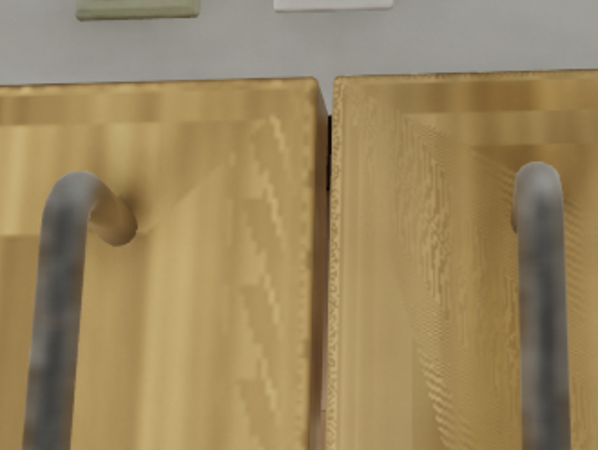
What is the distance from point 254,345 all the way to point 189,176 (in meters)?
0.04

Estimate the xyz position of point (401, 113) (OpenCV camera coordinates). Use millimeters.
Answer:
(21, -23, 236)

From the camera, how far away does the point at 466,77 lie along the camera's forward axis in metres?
0.24

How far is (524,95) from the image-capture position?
233mm

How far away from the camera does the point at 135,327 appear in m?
0.23

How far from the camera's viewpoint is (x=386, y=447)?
216 millimetres

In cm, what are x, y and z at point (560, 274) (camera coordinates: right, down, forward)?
(4.3, 0.8, 18.8)

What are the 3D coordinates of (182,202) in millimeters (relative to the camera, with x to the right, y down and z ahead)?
(-24, -5, 237)

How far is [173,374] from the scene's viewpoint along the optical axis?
8.90 inches

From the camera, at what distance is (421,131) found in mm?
234

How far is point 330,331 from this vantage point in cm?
22.4

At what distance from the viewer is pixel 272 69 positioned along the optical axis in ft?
2.08

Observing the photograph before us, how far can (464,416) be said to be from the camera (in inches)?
8.47

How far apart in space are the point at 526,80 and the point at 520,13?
40.4 cm
